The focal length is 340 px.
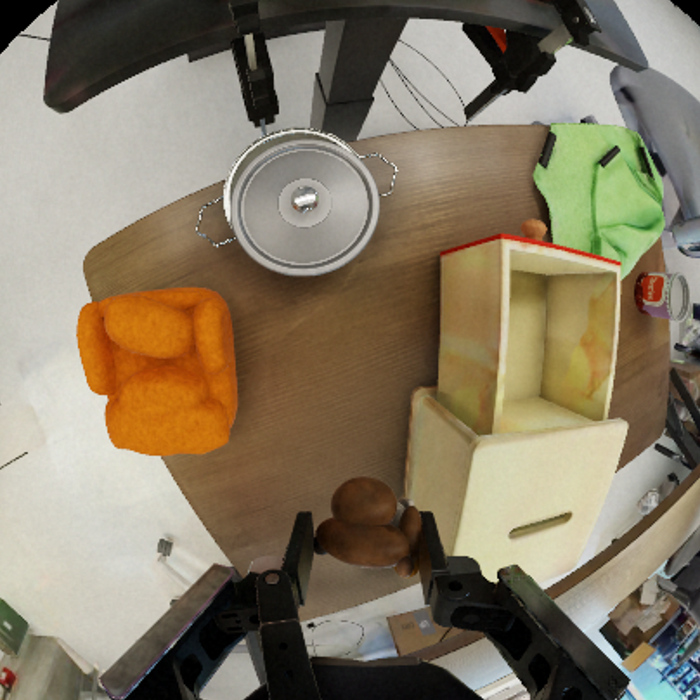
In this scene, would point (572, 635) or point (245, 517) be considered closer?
point (572, 635)

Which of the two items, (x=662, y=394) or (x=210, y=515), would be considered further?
(x=662, y=394)

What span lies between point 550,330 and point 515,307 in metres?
0.042

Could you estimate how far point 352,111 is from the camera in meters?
0.471

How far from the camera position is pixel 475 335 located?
0.208 metres

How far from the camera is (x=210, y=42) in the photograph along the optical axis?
157 mm

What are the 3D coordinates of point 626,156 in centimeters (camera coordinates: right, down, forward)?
(32.4, -24.6, 26.7)

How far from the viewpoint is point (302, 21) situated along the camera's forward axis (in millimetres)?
163

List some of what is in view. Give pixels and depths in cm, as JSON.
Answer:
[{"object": "wooden box", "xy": [534, 499], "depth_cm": 18.7}, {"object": "can", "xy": [650, 288], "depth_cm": 27.8}, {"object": "silver pot", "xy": [255, 146], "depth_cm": 19.8}, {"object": "silver lid", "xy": [312, 217], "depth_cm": 20.8}, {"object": "green cloth", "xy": [607, 167], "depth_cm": 25.9}]

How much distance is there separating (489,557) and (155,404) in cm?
24.4

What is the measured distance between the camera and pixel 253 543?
0.924ft

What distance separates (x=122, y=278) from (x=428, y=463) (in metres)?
0.285

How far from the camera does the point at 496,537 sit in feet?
0.615

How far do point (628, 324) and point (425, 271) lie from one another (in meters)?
0.275

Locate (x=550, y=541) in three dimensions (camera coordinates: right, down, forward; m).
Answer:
(0.155, 0.145, 0.200)

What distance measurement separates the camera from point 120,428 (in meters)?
0.183

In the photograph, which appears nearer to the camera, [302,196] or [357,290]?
[302,196]

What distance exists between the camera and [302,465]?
275mm
